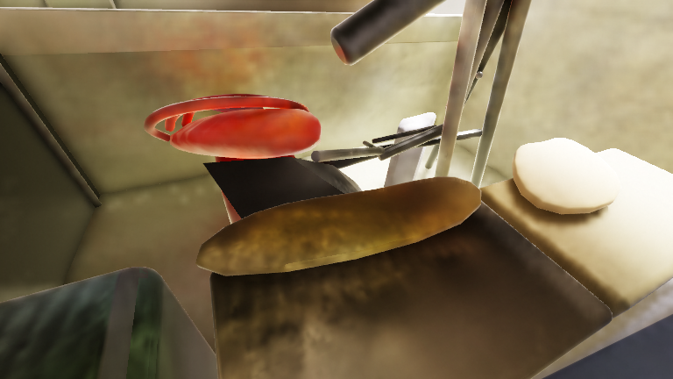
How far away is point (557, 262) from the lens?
0.105m

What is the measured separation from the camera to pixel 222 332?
0.242ft

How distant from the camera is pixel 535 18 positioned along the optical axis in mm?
273

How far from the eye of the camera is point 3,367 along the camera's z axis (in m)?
0.068

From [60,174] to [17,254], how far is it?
0.081 meters

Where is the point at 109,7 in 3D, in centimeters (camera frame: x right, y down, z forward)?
(-17.9, -14.3, 20.6)

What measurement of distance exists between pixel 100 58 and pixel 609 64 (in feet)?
1.402

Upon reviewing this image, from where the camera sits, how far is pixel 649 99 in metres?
0.213

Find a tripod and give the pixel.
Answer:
(511, 14)

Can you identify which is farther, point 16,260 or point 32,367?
point 16,260

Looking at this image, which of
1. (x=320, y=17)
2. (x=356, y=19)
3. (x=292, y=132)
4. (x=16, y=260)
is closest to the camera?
(x=356, y=19)

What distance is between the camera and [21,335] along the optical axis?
2.89 inches

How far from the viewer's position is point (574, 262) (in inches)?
3.98

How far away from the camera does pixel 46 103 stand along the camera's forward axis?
0.688 feet

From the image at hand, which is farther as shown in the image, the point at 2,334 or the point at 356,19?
the point at 356,19

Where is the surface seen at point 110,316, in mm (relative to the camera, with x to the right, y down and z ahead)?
(-68, 38, 79)

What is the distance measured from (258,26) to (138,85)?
0.381 ft

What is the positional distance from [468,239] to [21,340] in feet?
0.480
